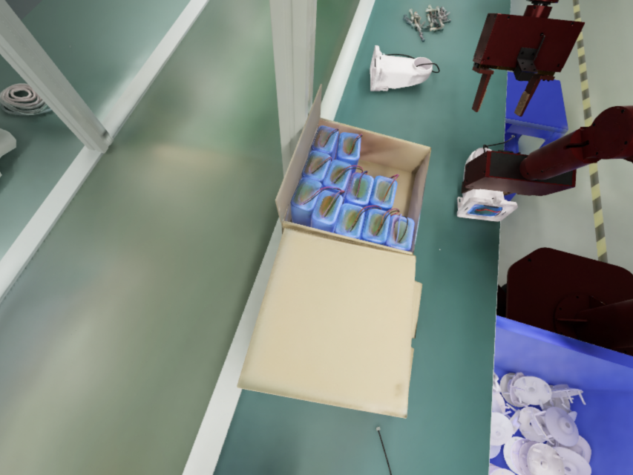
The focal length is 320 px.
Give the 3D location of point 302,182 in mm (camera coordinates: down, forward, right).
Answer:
(-89, 510, -23)

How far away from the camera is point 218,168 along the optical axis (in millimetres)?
687

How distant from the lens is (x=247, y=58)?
830mm

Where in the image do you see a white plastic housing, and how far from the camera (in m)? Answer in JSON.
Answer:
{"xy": [475, 196], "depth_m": 0.616}

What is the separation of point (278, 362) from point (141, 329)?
0.298 meters

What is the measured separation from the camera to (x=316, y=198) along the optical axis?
500mm

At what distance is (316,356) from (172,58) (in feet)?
2.723

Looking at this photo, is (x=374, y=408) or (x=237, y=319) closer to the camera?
(x=374, y=408)

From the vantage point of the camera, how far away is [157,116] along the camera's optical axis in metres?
0.738

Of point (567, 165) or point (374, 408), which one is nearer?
point (374, 408)

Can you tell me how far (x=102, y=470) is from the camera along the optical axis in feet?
1.522

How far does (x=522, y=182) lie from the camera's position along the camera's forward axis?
1.677ft

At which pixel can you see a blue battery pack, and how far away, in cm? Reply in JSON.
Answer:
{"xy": [304, 205], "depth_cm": 49.3}

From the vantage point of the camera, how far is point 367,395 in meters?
0.384

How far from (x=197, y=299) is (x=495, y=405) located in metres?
0.827

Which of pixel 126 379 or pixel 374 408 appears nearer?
pixel 374 408

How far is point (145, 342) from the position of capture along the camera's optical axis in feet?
1.763

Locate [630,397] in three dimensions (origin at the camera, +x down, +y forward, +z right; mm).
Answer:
(374, 750, 734)

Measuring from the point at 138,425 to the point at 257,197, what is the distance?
1.449 feet
